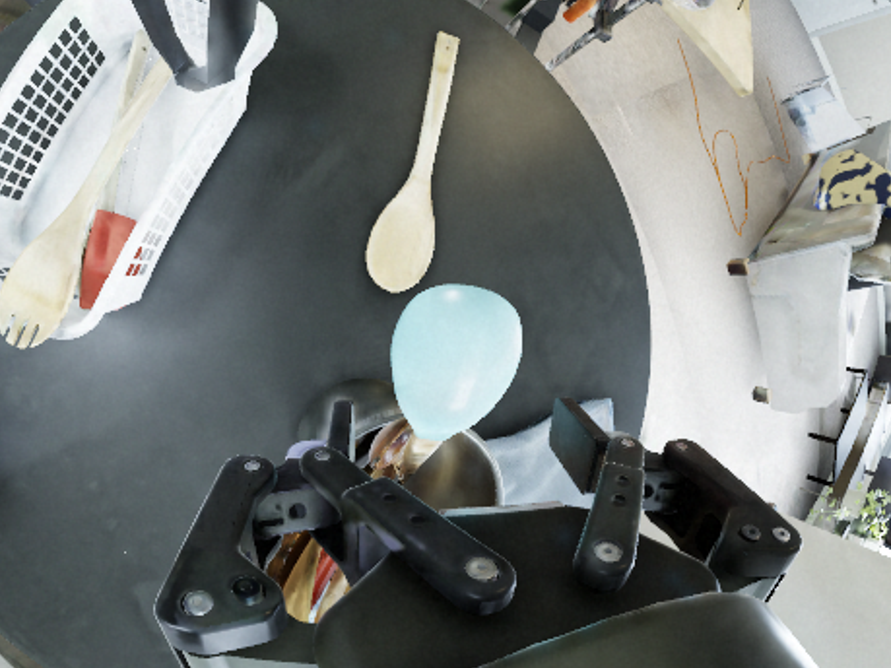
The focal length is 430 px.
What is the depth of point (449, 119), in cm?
41.6
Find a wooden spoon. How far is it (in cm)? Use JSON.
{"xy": [406, 253], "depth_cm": 40.9}
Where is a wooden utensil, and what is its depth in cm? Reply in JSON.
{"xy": [39, 270], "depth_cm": 24.2}
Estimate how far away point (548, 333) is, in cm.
46.2
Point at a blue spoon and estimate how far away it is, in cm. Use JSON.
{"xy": [447, 344], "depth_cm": 17.1}
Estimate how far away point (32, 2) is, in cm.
78.7
